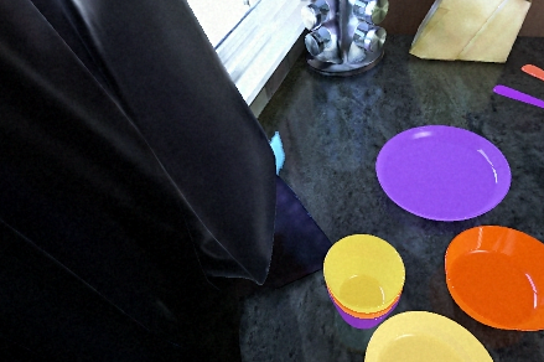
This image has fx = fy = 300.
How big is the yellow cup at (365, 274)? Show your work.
Physical size ≈ 7.7 cm
Edges: (334, 243), (392, 301)
Size in pixels = √((392 - 334)² + (301 - 243)²) = 82 px
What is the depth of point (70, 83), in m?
0.209
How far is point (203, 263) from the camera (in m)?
0.396
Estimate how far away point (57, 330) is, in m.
0.269
